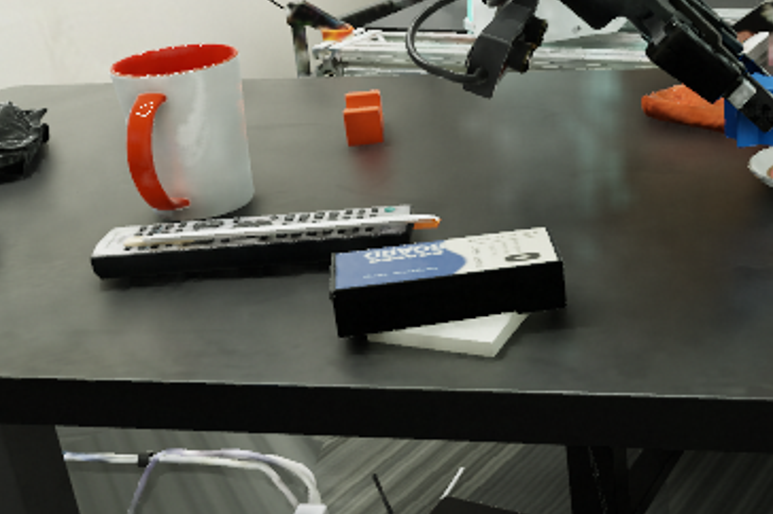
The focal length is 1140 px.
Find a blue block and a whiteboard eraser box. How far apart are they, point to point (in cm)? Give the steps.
Blue block: pixel (748, 130), depth ≈ 75.9 cm
Whiteboard eraser box: pixel (483, 264), depth ≈ 62.8 cm
Offset across the image ≈ 18.9 cm
Depth offset = 75.9 - 62.8 = 13.1 cm
Straight-line distance = √(offset across the image² + depth offset²) = √(18.9² + 13.1²) = 23.0 cm
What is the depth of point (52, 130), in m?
1.07
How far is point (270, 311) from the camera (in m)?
0.68
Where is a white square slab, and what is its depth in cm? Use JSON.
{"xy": [489, 338], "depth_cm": 60.7}
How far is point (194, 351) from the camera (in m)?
0.64
